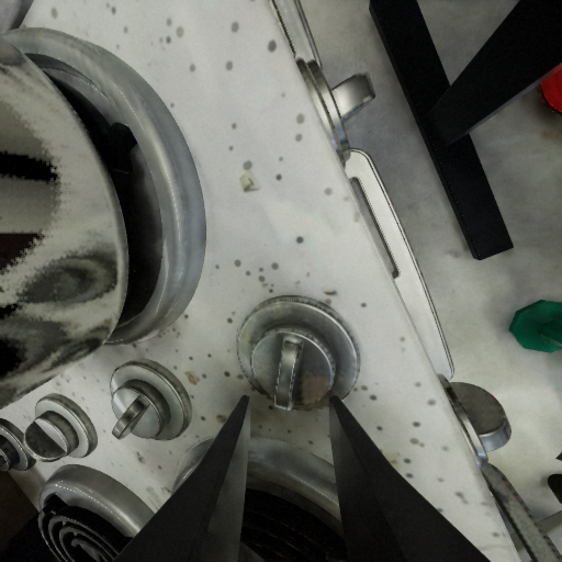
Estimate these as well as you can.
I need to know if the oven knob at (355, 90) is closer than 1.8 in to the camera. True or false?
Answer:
false
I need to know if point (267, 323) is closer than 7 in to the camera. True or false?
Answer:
true
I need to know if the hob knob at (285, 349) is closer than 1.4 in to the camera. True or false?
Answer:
false
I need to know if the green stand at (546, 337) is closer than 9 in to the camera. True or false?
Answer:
false
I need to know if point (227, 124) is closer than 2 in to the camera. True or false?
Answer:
false
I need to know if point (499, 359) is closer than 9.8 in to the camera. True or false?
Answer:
false
